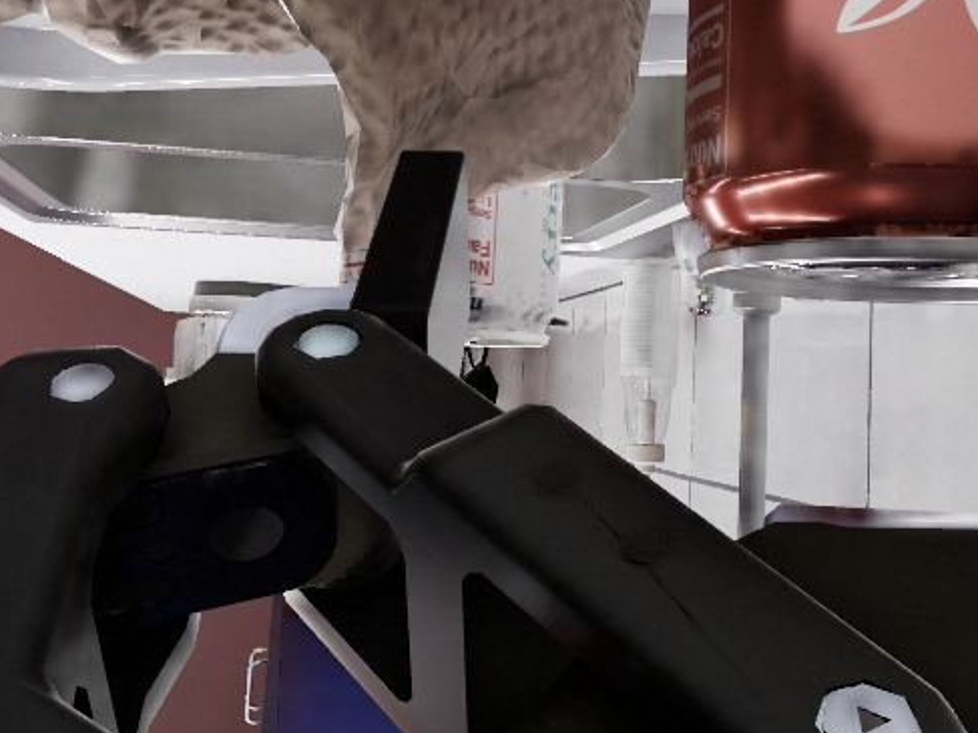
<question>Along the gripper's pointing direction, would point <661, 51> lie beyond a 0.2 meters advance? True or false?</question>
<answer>True.</answer>
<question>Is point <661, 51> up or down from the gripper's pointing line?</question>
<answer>down</answer>
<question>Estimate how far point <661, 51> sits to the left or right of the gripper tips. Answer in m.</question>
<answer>0.010 left</answer>
